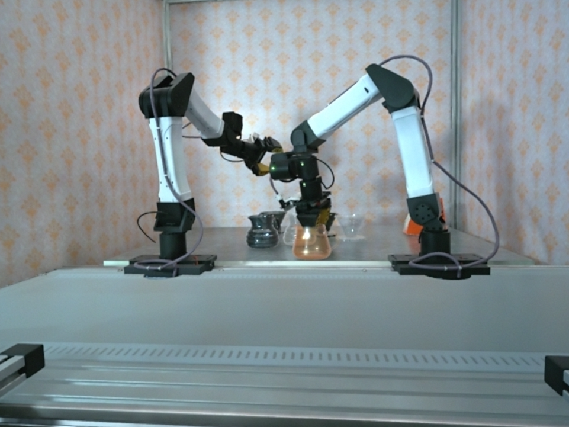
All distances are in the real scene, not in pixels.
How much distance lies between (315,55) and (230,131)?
0.726 m

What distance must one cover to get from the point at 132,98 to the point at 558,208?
134.7 centimetres

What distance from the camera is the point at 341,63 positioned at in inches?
62.68

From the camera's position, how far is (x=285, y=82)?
1623mm

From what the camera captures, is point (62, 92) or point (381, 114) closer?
point (62, 92)

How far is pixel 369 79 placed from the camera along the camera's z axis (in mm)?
859

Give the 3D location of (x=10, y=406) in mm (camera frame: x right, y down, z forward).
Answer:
(-266, 187, 366)

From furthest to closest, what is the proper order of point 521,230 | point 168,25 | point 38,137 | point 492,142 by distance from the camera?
point 168,25 > point 492,142 > point 521,230 > point 38,137

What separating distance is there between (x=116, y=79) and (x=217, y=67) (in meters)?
0.512

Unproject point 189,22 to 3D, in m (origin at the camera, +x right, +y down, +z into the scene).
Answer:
(-0.414, -0.828, 1.632)

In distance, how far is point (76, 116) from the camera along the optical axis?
103.7 cm

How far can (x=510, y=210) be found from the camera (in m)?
1.170

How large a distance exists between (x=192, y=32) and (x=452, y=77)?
1.106 m

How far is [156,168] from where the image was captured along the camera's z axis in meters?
1.552

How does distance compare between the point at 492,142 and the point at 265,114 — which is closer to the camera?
the point at 492,142

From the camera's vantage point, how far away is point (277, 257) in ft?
3.324

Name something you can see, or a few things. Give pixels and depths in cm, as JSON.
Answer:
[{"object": "dark grey glass pitcher", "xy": [263, 227], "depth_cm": 114.5}, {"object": "clear dripper", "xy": [347, 226], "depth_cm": 121.9}, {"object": "orange pitcher", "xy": [315, 240], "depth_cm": 96.1}]

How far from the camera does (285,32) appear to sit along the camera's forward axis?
1601mm
